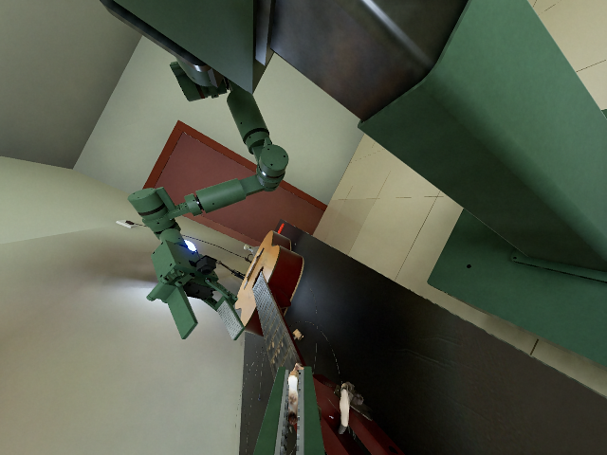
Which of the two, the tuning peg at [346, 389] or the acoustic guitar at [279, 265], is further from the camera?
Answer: acoustic guitar
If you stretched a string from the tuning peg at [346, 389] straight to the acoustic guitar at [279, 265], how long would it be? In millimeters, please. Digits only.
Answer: 392
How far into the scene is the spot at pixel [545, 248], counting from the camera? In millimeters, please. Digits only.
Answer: 385
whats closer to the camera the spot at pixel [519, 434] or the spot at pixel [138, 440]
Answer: spot at pixel [519, 434]
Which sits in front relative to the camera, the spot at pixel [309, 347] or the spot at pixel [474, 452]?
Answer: spot at pixel [474, 452]
